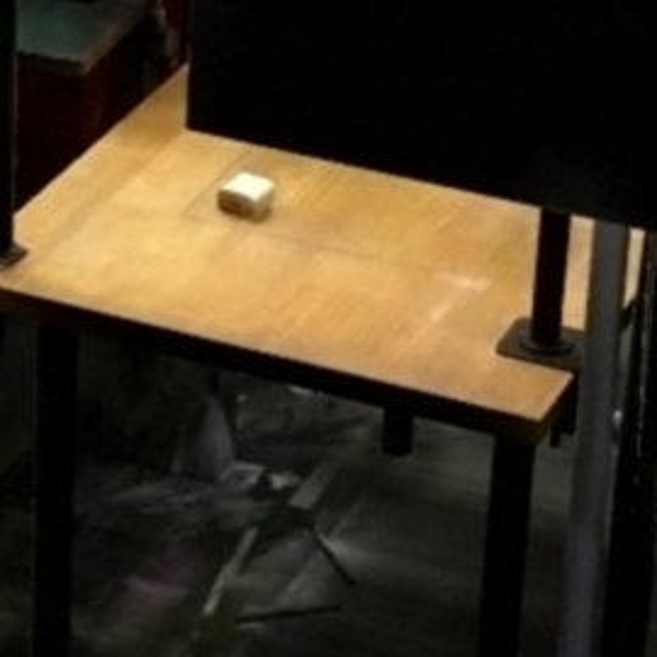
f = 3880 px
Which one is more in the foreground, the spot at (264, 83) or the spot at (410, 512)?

Closer: the spot at (264, 83)

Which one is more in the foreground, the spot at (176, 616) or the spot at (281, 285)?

Closer: the spot at (281, 285)

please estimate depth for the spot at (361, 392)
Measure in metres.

Looks like 3.56 m.

